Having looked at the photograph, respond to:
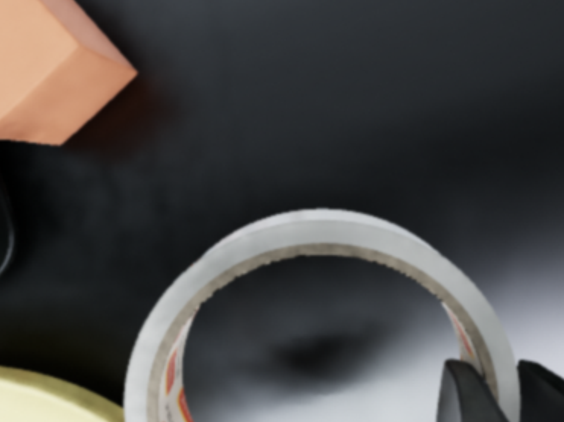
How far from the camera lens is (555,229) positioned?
13.7cm

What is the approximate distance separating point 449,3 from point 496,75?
0.087 feet

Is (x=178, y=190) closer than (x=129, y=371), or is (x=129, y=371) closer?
(x=129, y=371)

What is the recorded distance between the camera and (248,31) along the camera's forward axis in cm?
13.7

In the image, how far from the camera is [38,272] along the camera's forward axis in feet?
0.50

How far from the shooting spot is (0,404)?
6.05 inches

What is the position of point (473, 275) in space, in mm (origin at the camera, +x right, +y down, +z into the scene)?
(64, 22, 141)

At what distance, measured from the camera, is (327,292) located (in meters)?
0.14

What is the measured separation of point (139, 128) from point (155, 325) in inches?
2.74

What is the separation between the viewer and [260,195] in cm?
14.3

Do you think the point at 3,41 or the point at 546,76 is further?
the point at 546,76

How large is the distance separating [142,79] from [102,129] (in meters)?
0.02

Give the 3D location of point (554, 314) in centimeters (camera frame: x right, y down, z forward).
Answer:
(9.3, 3.5, 14.1)

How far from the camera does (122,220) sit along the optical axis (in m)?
0.15

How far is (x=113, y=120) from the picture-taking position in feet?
0.47
